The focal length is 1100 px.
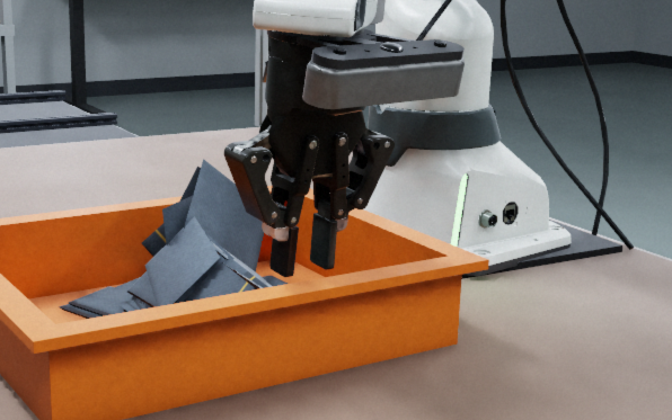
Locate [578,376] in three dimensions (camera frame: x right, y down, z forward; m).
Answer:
(0.179, 0.123, 0.817)

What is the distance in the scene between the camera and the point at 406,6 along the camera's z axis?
3.328ft

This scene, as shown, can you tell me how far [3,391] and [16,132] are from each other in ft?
4.212

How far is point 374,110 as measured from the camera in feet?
3.447

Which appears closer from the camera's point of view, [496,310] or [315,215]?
[315,215]

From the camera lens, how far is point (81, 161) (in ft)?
4.821

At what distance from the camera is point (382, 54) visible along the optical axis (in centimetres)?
69.4

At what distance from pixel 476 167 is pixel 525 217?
0.095 m

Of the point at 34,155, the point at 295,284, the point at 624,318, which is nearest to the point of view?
the point at 295,284

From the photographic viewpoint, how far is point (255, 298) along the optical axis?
742 mm

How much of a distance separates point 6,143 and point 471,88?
1087mm

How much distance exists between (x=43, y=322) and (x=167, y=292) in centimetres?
15.8

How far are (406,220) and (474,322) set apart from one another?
15.4cm

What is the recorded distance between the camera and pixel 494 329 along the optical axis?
907 mm

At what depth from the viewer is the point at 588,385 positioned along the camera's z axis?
80.2 centimetres

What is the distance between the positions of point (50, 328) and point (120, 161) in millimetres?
820

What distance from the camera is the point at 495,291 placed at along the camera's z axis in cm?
100.1

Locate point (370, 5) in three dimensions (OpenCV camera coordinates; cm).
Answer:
(2.2, -13.4, 72.6)

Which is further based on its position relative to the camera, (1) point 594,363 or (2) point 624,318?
(2) point 624,318

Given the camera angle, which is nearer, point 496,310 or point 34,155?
point 496,310

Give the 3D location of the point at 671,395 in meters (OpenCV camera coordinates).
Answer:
(0.238, 0.132, 0.790)

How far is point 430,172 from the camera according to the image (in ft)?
3.374

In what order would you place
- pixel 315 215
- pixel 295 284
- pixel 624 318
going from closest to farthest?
pixel 295 284
pixel 315 215
pixel 624 318
